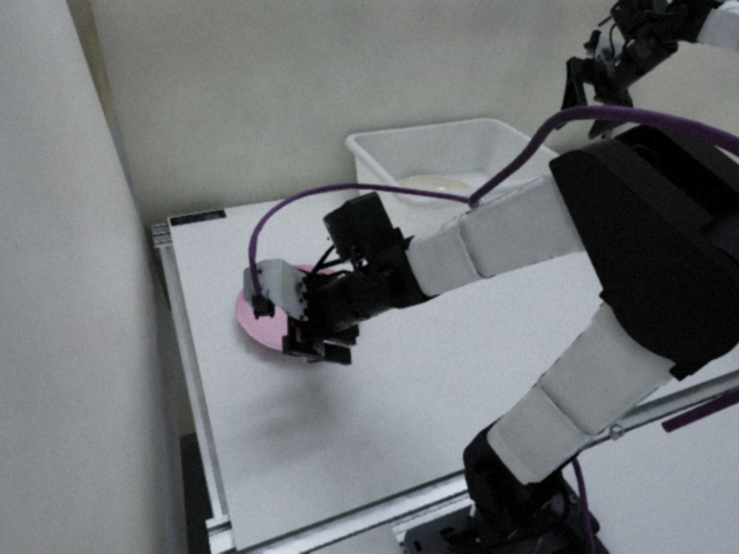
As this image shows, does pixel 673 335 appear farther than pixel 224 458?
No

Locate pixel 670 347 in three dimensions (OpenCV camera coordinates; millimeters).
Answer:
(153, 36, 264)

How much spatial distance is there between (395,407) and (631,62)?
0.709 meters

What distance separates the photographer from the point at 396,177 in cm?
115.6

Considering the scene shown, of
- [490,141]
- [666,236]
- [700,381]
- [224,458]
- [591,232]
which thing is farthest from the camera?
[490,141]

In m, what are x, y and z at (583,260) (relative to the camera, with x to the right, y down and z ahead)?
(0.407, -0.032, 0.977)

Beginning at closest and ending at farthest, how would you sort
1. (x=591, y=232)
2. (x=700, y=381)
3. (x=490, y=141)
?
(x=591, y=232), (x=700, y=381), (x=490, y=141)

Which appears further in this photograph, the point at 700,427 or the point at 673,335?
the point at 700,427

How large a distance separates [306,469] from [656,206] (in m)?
0.479

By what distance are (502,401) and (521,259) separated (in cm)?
39.2

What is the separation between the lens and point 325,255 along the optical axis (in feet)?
1.859

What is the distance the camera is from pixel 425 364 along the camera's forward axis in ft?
2.414

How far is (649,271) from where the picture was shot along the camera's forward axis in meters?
0.259

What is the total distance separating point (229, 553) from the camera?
0.528m

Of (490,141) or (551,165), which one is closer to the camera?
(551,165)

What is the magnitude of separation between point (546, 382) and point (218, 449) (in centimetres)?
40.9

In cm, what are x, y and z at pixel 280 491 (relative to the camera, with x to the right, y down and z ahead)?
(-10.2, 24.3, 56.5)

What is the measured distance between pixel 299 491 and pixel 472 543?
0.193m

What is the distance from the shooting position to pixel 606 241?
272 mm

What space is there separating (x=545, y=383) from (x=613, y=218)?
15.4 centimetres

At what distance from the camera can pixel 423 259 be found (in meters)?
0.429

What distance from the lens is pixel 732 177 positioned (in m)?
0.282

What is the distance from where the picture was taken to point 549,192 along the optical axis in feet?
1.014
